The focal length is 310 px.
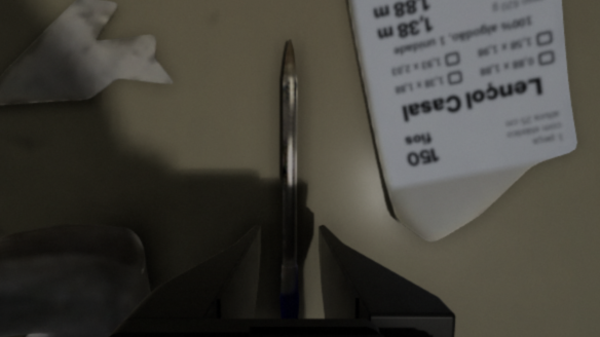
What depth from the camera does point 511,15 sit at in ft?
0.484

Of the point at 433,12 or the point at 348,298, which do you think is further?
the point at 433,12

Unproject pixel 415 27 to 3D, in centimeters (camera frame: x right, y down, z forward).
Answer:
(5.4, -6.6, 14.7)

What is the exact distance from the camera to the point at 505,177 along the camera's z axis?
0.510ft

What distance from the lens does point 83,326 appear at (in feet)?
0.413

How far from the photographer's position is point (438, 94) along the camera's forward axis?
0.151m

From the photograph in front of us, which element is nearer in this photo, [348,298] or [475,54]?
[348,298]

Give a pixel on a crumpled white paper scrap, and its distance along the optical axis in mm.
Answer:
(68, 50), 143 mm

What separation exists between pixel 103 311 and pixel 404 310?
126mm

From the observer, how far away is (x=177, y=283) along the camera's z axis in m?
0.085

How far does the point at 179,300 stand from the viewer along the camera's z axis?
7.6cm

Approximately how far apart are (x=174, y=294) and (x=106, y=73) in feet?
0.393

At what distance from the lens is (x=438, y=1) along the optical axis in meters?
0.146

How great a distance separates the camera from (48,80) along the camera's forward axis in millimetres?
145

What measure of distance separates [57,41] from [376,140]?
6.30 inches

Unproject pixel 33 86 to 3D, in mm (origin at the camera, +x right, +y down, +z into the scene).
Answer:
(-129, -39, 145)

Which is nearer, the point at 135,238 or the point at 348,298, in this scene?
the point at 348,298

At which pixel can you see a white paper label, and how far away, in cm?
[500, 70], 15.1 cm

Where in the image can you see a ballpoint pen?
(287, 139)

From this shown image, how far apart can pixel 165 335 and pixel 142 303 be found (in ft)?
0.053
